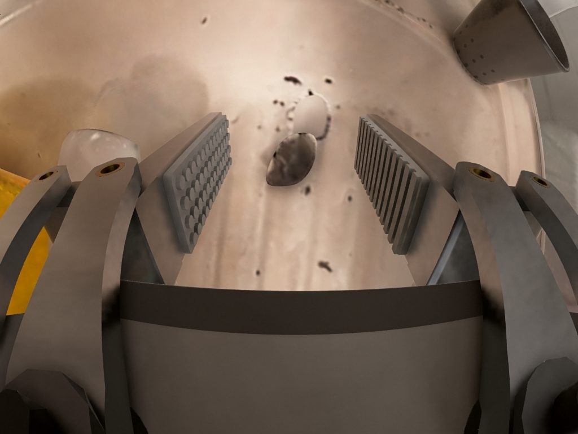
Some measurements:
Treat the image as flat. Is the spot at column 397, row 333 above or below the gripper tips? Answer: below
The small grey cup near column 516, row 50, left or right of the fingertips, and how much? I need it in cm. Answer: right 11.2 centimeters
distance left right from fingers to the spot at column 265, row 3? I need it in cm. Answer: left 1.5 centimeters
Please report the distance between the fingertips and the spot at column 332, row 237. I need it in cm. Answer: 6.9 centimeters
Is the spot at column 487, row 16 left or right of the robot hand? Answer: right
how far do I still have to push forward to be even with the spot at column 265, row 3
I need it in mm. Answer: 60 millimeters
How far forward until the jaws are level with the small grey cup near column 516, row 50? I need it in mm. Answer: 13 millimeters
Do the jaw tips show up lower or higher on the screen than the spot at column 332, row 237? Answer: higher
